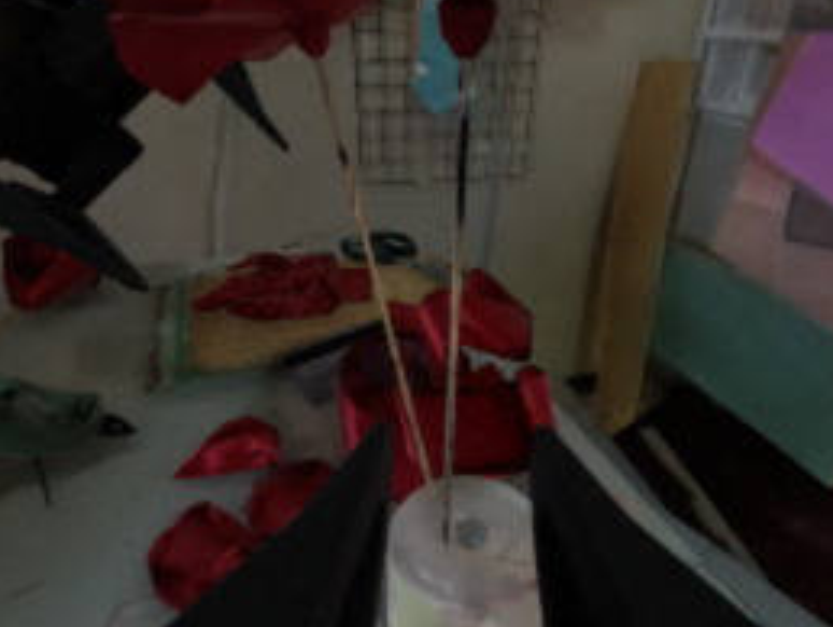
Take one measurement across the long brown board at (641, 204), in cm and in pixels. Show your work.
True size ≈ 86.4 cm
Edge pixels: (606, 429), (665, 61)
Size in the image = sqrt((665 - 606)^2 + (429 - 61)^2) = 373 px
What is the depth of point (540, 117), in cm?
109.2
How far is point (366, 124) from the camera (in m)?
0.988
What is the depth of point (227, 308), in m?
0.389
